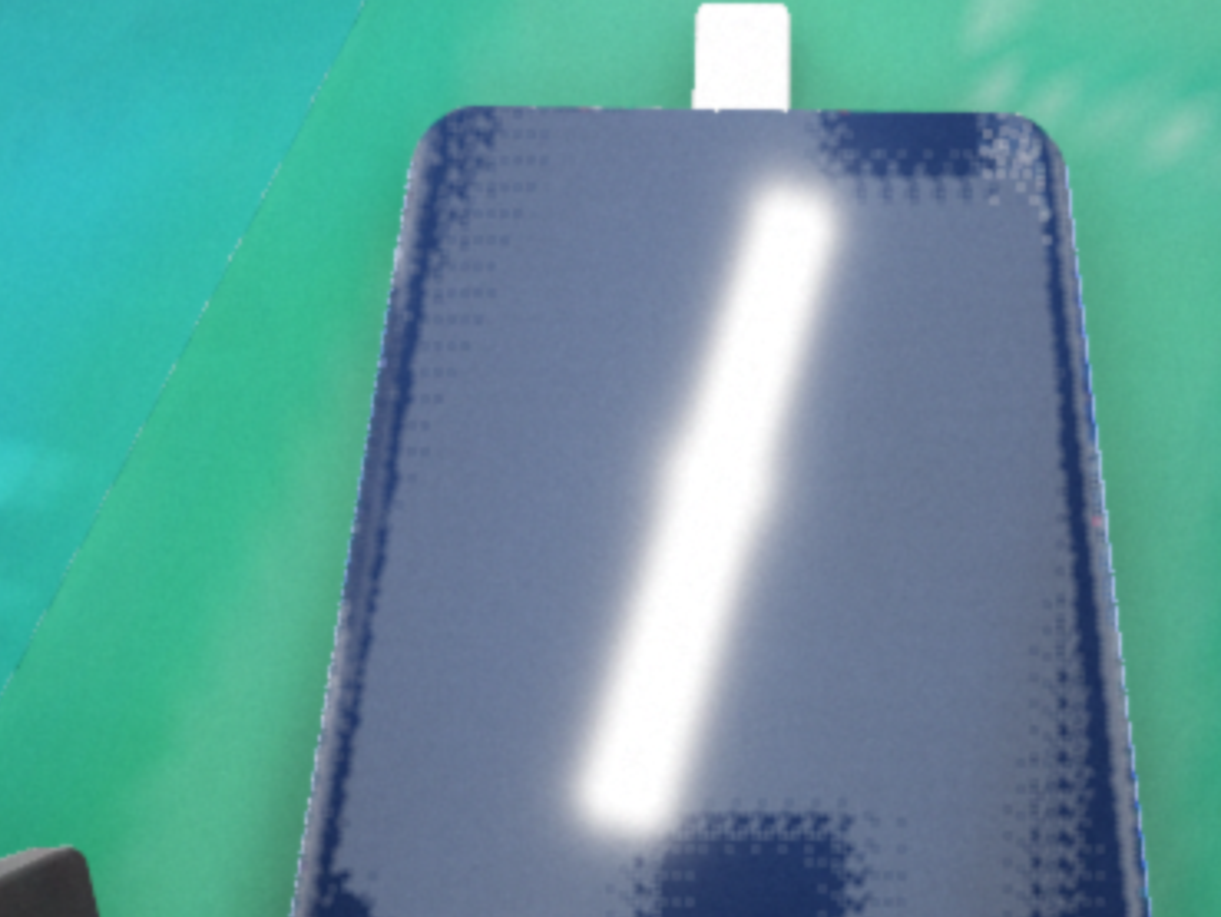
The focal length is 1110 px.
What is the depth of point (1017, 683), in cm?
10.2
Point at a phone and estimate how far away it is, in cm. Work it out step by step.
Pixel: (693, 478)
Opposite edges: (325, 705), (1127, 705)
Apparent span = 1127 - 325 = 802 px
Real span ~ 7.2 cm
Distance = focal length * real span / apparent span = 1110 * 7.2 / 802 = 10.0 cm
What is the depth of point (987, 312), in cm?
11.6
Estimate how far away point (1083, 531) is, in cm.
10.7
